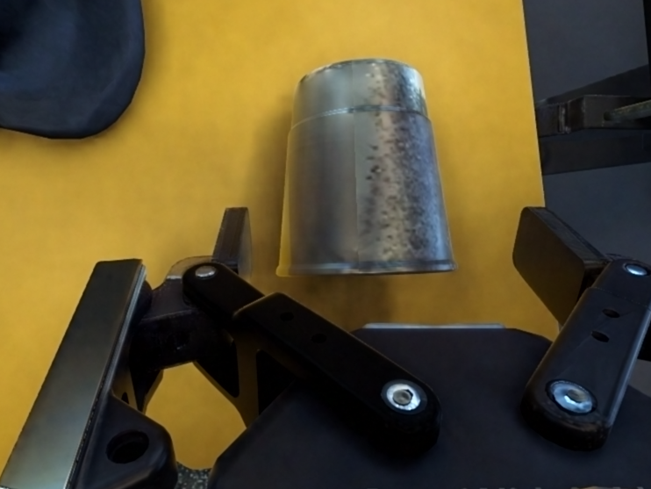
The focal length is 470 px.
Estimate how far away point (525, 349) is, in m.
0.090
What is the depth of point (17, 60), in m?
0.166
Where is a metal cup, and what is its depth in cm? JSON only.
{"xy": [344, 141], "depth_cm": 15.1}
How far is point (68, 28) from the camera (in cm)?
16.9
